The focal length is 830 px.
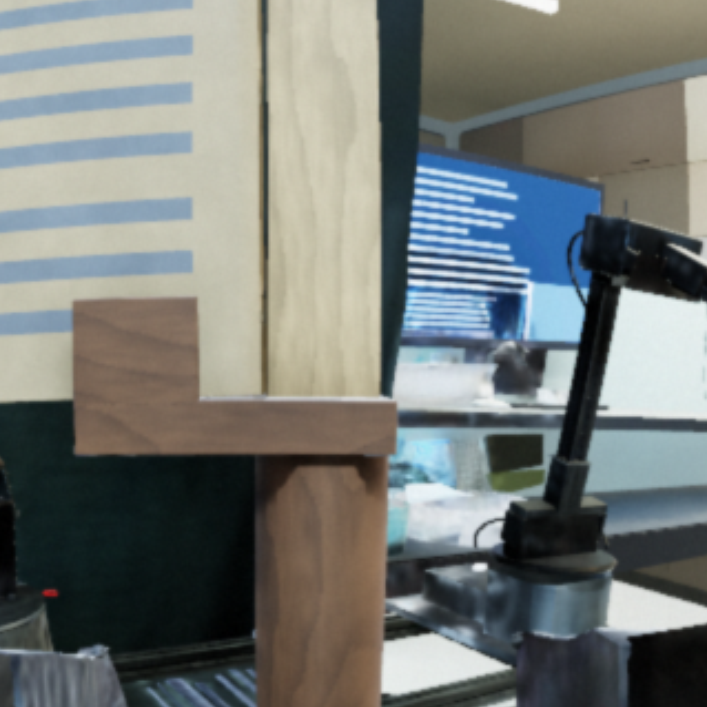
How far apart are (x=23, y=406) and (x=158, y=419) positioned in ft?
1.905

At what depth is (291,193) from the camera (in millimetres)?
109

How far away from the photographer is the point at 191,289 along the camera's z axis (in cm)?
10.4

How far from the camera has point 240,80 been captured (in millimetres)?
105

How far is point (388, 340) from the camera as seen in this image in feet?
3.028

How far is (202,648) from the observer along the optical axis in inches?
25.97

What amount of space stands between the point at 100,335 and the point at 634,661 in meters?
0.072

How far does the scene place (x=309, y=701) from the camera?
10.4 cm

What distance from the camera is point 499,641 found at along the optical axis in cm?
69.3

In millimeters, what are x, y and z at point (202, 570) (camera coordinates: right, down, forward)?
(-135, 194, 712)

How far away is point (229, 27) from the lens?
0.345 feet

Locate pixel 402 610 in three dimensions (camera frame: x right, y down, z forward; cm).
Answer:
(5.0, 25.2, 78.6)

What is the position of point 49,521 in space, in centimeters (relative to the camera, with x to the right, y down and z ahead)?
(-25.4, 13.6, 64.5)

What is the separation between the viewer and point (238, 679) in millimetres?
643

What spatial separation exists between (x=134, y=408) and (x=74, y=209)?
2.8 cm
